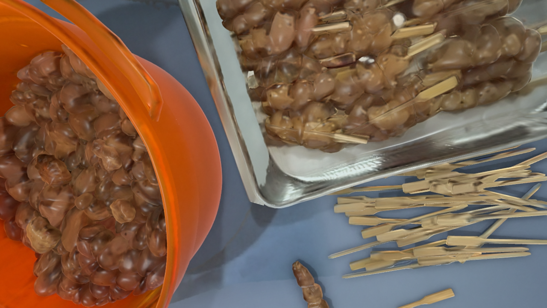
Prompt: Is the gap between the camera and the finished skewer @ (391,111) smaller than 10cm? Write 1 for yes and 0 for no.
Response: 0

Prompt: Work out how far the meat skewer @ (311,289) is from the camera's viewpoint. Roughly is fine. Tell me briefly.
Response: The meat skewer @ (311,289) sits about 30cm away.

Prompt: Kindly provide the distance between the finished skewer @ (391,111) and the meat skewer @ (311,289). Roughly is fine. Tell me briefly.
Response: roughly 21cm

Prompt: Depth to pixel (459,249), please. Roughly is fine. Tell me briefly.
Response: It's 27cm away.

